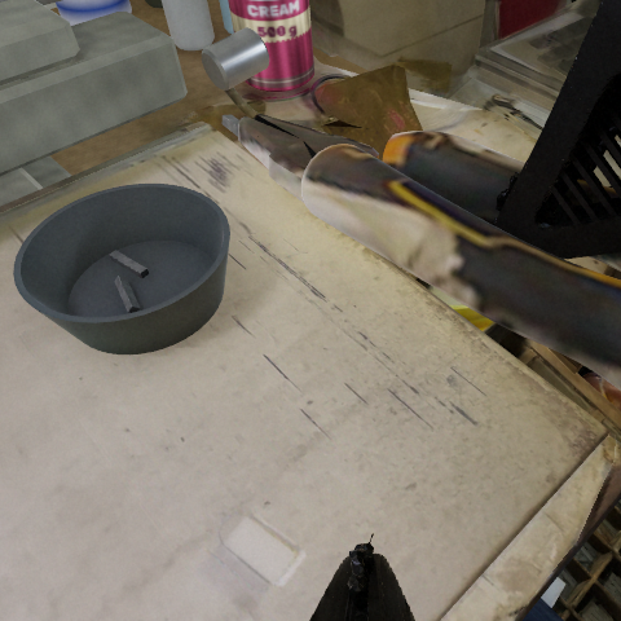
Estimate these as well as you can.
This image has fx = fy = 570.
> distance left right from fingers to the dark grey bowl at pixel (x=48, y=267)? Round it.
Left 6 in
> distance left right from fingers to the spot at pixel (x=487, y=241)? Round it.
Right 1 in
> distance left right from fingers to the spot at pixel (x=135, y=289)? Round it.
Left 5 in
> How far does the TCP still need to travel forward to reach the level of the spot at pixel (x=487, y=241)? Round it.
Approx. 2 in
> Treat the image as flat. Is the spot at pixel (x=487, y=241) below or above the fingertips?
Above
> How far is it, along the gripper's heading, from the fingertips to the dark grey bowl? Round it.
Approx. 7 in
